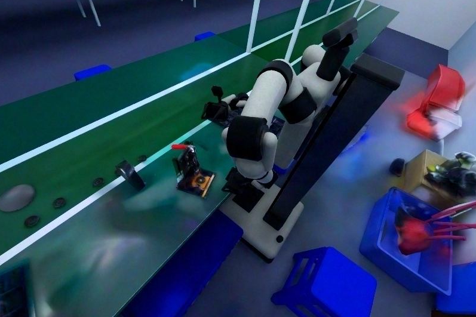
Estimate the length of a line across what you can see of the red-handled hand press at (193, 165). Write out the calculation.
Physical size ~ 24.5 cm
Edge pixels: (190, 140), (198, 196)
Apparent size = sqrt((198 - 190)**2 + (196 - 140)**2) = 57 px
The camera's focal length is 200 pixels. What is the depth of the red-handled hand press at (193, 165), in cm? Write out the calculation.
Distance from the camera = focal length * physical size / apparent size = 200 * 24.5 / 57 = 86.0 cm
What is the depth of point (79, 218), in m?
0.74
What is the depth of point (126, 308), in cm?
78.7
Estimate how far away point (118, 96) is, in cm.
116.6
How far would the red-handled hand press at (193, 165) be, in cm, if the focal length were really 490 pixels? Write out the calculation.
Distance from the camera = focal length * physical size / apparent size = 490 * 24.5 / 57 = 210.6 cm
